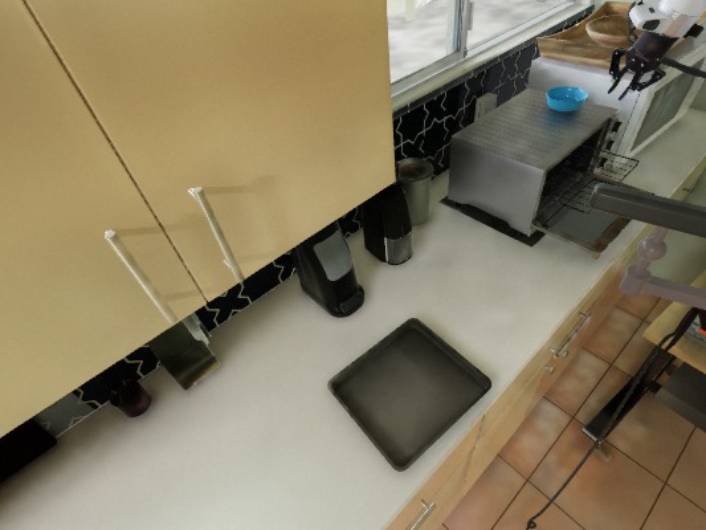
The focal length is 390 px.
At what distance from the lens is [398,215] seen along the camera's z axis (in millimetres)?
1051

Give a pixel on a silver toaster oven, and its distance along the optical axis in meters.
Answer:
[509, 153], 1.050 meters

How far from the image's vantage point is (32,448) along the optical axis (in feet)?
2.80

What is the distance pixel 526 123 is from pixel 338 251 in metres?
0.70

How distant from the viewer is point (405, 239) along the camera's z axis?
1.11 metres

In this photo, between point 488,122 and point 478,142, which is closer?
point 478,142

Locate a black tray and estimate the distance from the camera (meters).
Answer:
(396, 388), 0.881 meters

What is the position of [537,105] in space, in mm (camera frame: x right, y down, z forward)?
(587, -507, 1224)

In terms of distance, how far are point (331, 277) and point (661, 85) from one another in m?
1.17

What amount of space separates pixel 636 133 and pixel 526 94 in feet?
1.21

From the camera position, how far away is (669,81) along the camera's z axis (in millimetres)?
1196

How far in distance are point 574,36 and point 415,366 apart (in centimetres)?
139.4

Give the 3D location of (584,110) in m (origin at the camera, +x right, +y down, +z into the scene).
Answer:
(0.705, -0.467, 1.166)

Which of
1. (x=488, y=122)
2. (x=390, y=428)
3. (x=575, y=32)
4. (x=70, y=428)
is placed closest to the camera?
(x=390, y=428)

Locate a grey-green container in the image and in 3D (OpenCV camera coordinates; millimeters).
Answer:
(417, 172), at (199, -279, 1173)

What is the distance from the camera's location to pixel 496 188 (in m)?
1.13

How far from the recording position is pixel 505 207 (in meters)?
1.15

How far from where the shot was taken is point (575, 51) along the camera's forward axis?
1.35 metres

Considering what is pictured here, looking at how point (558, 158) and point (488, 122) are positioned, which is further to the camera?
point (488, 122)

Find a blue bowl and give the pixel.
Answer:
(563, 98)

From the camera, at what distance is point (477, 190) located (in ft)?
3.90
